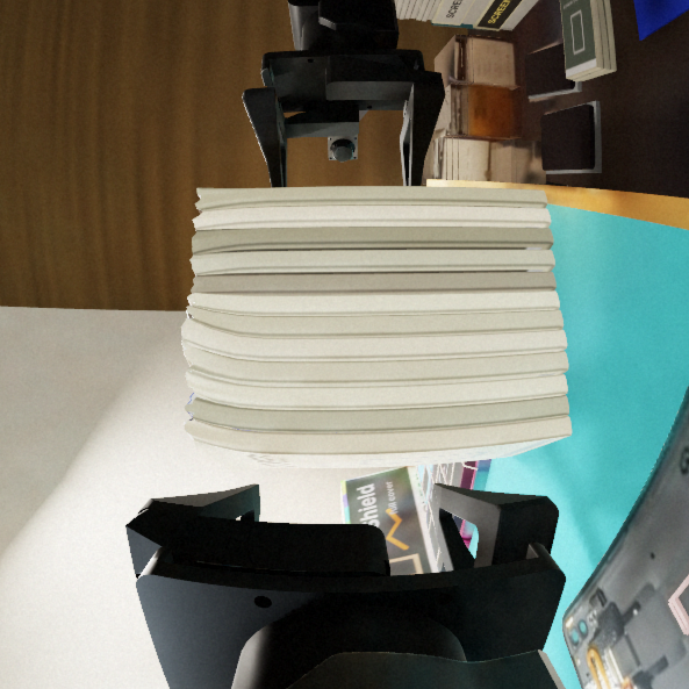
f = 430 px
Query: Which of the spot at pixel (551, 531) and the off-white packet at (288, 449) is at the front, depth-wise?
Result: The spot at pixel (551, 531)
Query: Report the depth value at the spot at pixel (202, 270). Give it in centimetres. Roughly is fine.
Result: Approximately 18 cm
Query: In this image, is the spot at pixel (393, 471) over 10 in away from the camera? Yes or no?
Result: Yes
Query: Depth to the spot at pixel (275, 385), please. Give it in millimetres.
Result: Approximately 175 mm
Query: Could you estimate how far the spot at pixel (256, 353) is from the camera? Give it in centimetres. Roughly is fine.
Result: Approximately 17 cm
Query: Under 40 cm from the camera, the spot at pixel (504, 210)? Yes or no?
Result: Yes
